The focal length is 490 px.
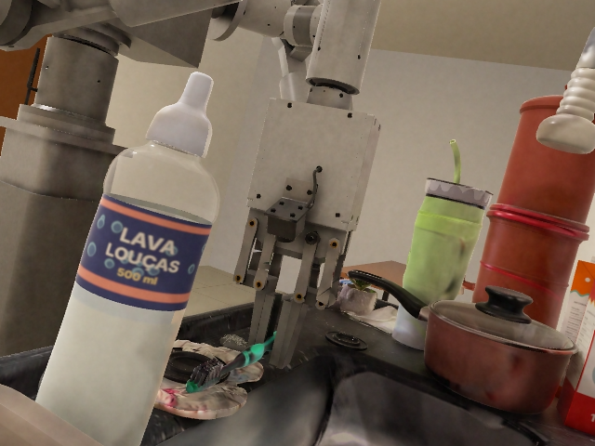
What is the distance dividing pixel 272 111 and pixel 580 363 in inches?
20.46

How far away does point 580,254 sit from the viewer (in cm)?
170.7

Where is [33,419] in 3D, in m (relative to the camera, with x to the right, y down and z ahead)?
(-0.100, 0.074, 0.183)

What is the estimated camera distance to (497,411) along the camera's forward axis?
2.025 feet

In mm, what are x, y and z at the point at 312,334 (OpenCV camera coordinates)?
(23, 168, 734)

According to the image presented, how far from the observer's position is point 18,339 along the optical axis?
2.248 feet

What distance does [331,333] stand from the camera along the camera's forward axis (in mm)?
748

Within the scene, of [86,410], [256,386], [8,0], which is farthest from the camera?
[256,386]

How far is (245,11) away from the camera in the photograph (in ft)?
3.005

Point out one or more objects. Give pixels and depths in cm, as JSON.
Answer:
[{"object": "green tumbler", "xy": [443, 234], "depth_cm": 75.8}, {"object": "detergent bottle", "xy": [135, 274], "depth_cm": 23.7}, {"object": "brown saucepan", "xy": [507, 375], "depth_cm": 59.3}, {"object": "black disc", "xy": [354, 341], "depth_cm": 73.6}, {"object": "glass saucepan lid", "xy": [520, 331], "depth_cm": 61.4}]

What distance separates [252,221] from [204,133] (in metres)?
0.171

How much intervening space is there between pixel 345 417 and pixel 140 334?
0.518 metres

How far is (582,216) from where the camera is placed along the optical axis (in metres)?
1.008

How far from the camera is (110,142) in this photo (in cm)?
74.8

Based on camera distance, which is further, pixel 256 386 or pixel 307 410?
pixel 307 410

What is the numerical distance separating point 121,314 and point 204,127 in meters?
0.101

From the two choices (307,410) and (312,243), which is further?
(307,410)

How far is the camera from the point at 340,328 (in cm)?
80.6
